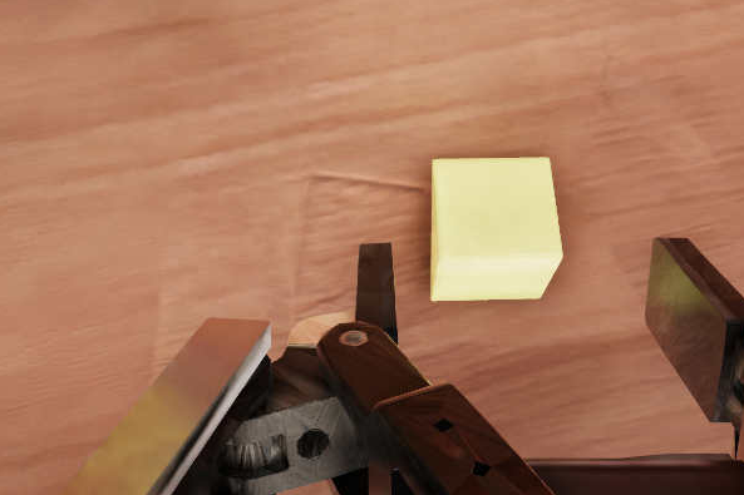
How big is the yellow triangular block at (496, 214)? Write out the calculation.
Real span: about 3.9 cm
Opposite edges: (496, 157), (496, 299)
Span in pixels = 299 - 157 = 142 px
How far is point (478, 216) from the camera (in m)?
0.18
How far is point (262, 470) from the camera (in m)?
0.12
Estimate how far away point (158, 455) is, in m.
0.09
